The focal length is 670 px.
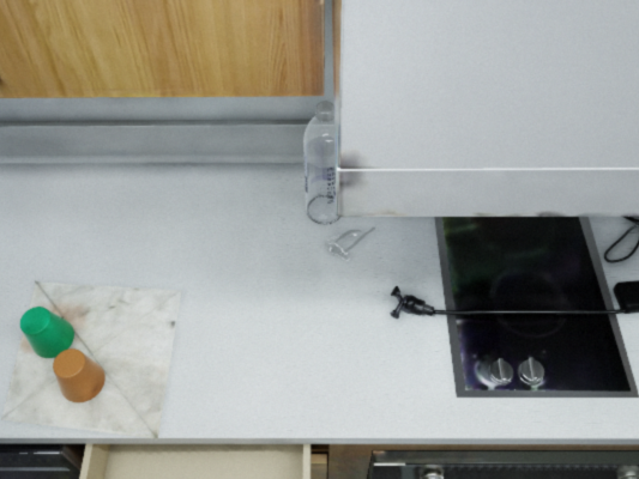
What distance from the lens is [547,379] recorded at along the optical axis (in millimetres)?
1176

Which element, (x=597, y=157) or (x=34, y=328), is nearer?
(x=597, y=157)

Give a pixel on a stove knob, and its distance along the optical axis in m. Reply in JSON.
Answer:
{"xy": [529, 371], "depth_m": 1.165}

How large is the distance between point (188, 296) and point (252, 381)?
0.21 meters

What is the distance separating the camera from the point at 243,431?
1.13m

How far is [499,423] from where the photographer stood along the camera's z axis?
1.14 m

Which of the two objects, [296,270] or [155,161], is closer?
[296,270]

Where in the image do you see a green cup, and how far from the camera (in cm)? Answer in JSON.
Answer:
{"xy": [42, 333], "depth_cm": 114.5}

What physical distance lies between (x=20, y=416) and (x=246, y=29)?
2.546 feet

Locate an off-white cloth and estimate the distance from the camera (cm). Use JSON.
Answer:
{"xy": [104, 326], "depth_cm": 123.7}

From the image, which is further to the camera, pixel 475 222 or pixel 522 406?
pixel 475 222

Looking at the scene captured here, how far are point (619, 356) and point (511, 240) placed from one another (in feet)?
0.96

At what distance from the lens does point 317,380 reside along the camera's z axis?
1180 millimetres

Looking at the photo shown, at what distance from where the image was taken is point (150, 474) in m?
1.25

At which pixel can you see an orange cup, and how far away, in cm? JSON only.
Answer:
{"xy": [73, 363], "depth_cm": 110.8}

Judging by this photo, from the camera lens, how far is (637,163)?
24.35 inches

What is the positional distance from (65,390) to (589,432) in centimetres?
87.9

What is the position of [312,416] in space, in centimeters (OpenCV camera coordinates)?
(-1.2, 30.0, 114.4)

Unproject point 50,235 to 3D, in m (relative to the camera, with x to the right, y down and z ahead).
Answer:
(-0.543, -0.008, 1.357)

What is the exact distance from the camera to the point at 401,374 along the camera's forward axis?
1.19m

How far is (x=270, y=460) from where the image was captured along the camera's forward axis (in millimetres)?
1260
